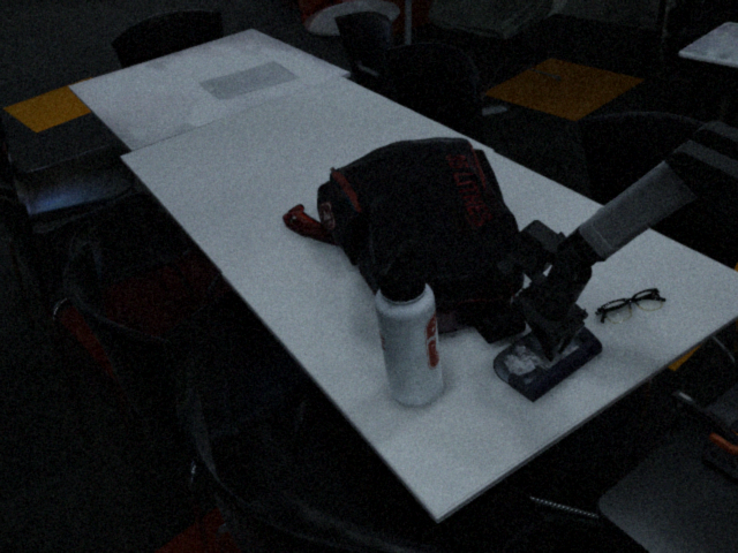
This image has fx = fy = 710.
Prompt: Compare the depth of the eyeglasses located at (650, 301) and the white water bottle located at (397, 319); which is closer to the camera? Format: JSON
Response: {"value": "white water bottle"}

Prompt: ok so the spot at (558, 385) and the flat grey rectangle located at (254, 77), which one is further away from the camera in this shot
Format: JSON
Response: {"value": "flat grey rectangle located at (254, 77)"}

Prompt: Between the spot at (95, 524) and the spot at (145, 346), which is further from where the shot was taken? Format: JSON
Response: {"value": "spot at (95, 524)"}

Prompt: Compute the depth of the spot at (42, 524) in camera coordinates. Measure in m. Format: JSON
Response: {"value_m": 1.94}

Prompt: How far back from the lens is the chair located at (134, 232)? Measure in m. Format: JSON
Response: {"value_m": 2.22}

